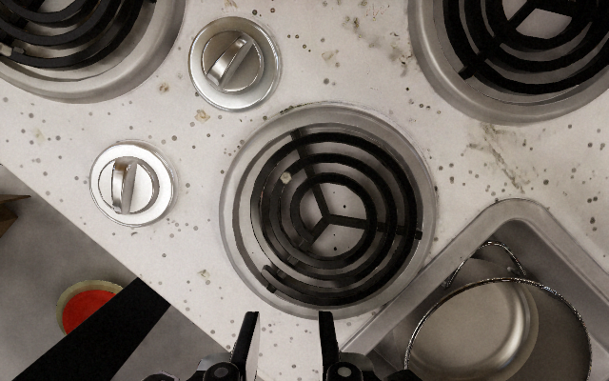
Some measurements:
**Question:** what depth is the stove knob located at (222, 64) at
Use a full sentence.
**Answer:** From the viewpoint of this photo, the stove knob located at (222, 64) is 18.0 cm away.

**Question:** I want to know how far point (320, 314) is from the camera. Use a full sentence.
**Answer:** Point (320, 314) has a depth from the camera of 15.2 cm.

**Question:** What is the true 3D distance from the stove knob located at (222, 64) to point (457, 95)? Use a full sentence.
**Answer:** Measured in 3D, the distance from the stove knob located at (222, 64) to point (457, 95) is 13.3 cm.

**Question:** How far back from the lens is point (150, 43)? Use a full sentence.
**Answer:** Point (150, 43) lies at roughly 18.7 cm from the camera.

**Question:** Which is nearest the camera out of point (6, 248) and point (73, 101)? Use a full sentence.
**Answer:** In this photo, of point (6, 248) and point (73, 101), the one closer to the camera is point (73, 101).

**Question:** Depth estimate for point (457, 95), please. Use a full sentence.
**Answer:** The camera depth at point (457, 95) is 19.3 cm.

